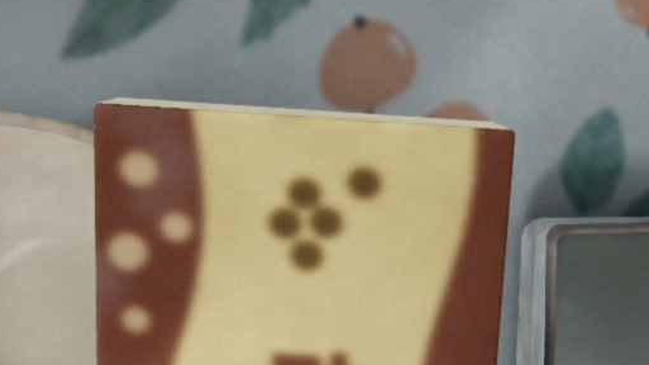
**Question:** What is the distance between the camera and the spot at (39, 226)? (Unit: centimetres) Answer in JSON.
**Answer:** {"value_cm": 23.1}

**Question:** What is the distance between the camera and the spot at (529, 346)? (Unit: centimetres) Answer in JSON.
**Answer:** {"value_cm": 23.4}

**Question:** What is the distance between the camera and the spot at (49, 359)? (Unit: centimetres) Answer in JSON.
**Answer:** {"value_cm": 23.8}

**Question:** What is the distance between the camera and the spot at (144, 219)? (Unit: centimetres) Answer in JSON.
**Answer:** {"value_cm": 13.1}

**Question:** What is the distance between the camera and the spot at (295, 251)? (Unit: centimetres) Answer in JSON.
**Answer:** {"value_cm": 13.2}

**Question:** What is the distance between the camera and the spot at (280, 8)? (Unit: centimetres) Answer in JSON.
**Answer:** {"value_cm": 23.4}

